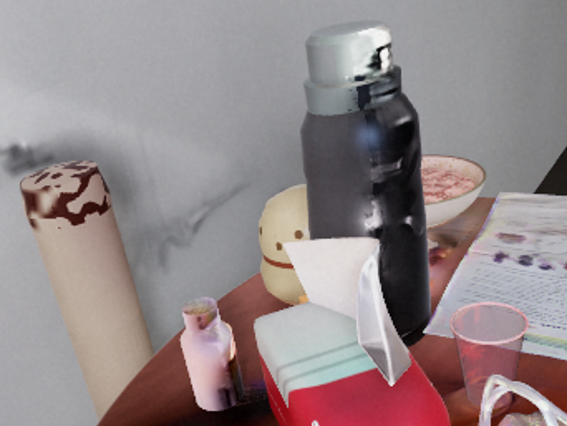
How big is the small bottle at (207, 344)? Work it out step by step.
Real size ≈ 10.6 cm
Edge pixels: (197, 298), (222, 409)
Size in pixels = √((222 - 197)² + (409 - 298)²) = 114 px
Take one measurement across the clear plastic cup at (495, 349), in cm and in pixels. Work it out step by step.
Real size ≈ 5.1 cm
Edge pixels: (459, 358), (522, 343)
Size in pixels = √((522 - 459)² + (358 - 343)²) = 65 px
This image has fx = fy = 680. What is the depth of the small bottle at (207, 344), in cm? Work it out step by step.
Depth = focal length · real size / size in pixels = 680 · 10.6 / 114 = 63.2 cm
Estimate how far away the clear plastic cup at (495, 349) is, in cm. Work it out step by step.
Depth = focal length · real size / size in pixels = 680 · 5.1 / 65 = 53.4 cm
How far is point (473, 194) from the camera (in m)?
0.848
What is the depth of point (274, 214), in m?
0.737
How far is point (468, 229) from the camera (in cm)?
87.1
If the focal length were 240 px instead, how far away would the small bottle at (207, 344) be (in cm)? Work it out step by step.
Depth = focal length · real size / size in pixels = 240 · 10.6 / 114 = 22.3 cm
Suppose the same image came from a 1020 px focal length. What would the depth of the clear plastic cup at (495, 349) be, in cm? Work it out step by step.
Depth = focal length · real size / size in pixels = 1020 · 5.1 / 65 = 80.0 cm
